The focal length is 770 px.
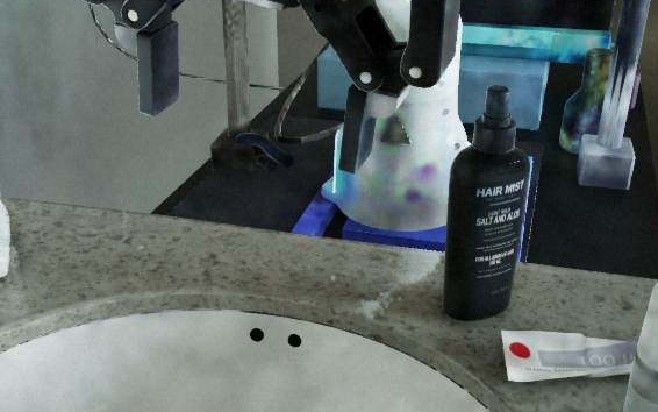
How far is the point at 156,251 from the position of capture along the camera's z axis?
65.6cm

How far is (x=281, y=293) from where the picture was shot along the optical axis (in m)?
0.60

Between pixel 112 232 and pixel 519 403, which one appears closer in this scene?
pixel 519 403

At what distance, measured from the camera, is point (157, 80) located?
1.059 feet

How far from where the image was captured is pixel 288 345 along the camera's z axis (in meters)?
0.61

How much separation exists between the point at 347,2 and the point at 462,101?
964 millimetres

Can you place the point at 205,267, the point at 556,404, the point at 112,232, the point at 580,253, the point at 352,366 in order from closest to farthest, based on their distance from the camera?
the point at 556,404 → the point at 352,366 → the point at 205,267 → the point at 112,232 → the point at 580,253

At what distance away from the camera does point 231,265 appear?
638 millimetres

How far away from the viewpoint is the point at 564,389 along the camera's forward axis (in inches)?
20.07

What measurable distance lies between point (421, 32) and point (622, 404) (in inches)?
13.38

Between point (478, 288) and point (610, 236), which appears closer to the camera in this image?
point (478, 288)

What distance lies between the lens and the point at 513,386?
512 mm

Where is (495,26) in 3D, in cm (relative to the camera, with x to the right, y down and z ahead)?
(26.6, -28.7, 123.0)

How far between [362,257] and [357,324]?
0.08 meters

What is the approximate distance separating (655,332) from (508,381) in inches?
5.46

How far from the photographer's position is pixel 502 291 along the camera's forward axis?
0.57 m

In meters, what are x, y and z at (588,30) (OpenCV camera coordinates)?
(0.405, -0.272, 1.202)

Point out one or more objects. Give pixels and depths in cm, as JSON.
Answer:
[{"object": "toothpaste tube", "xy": [579, 356], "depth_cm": 52.5}, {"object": "cable", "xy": [331, 130], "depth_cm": 99.4}, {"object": "black bottle", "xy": [470, 288], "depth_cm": 55.6}]
